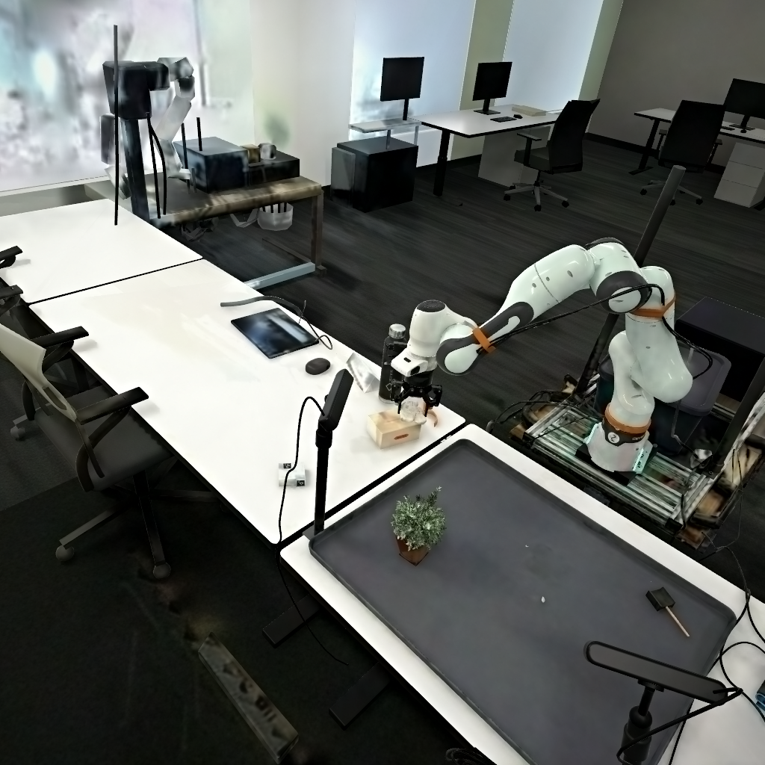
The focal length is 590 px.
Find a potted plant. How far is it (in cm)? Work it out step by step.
Location: (409, 531)
Opposite edges: (394, 534), (444, 522)
Apparent size = √((444 - 394)² + (534 - 522)²) = 51 px
True size ≈ 11.6 cm
Depth = focal length · true size / apparent size = 590 · 11.6 / 51 = 134.2 cm
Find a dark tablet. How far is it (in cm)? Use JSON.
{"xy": [276, 341], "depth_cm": 215.8}
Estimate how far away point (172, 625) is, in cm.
196.1
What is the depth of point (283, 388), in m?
1.94
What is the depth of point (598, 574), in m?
1.42
